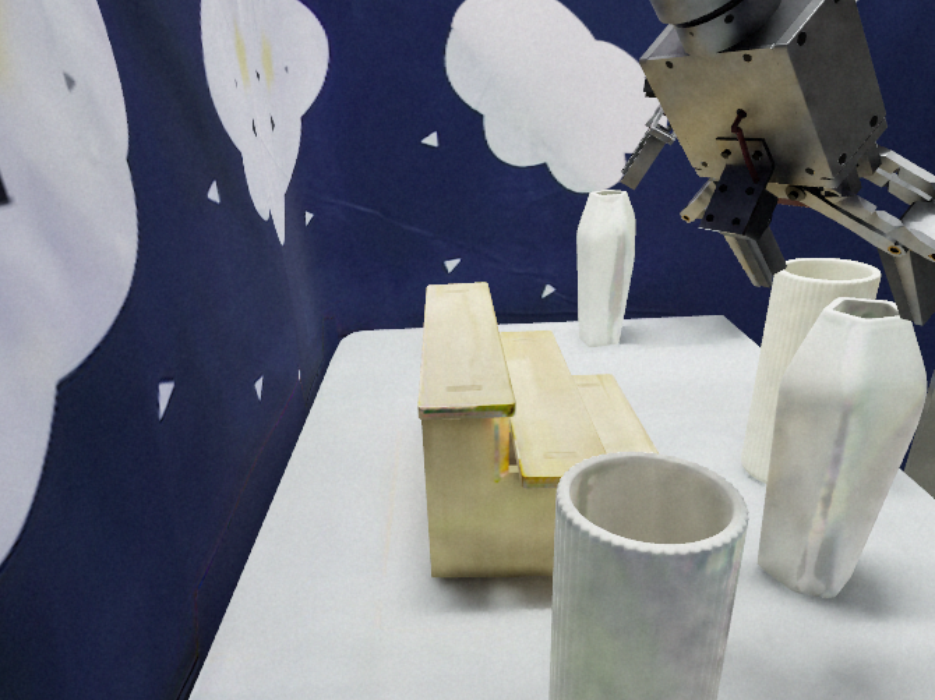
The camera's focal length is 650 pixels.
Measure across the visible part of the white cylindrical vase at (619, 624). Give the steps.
Physical size ≈ 7.5 cm
Endpoints: (551, 622), (729, 629)
Size in the image = √((729 - 551)² + (629 - 622)²) = 178 px
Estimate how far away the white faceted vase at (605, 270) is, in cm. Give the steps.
Physical size ≈ 22.2 cm
Endpoints: (605, 189), (605, 345)
Size in the image = 345 - 189 = 156 px
Depth = focal length × physical size / size in the image = 650 × 22.2 / 156 = 92.5 cm
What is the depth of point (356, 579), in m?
0.55
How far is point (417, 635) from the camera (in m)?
0.48
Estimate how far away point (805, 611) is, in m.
0.48
